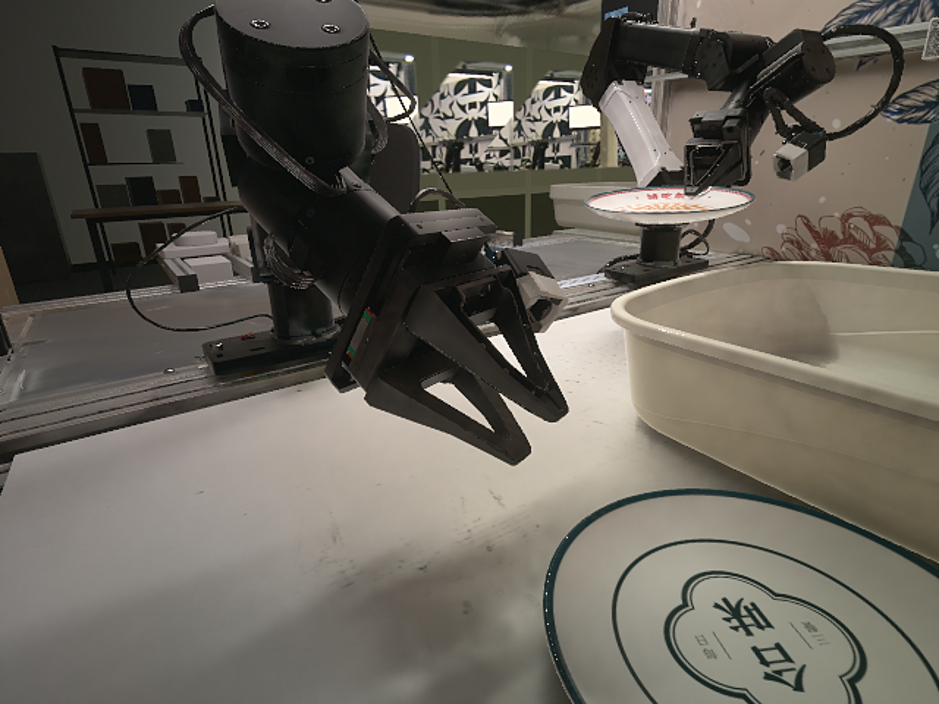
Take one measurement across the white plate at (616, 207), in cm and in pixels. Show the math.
True size ≈ 16.1 cm
Edge pixels: (583, 205), (747, 205)
Apparent size = 747 - 583 = 164 px
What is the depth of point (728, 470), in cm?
33.7
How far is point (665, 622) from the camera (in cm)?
22.0
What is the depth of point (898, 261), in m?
0.863
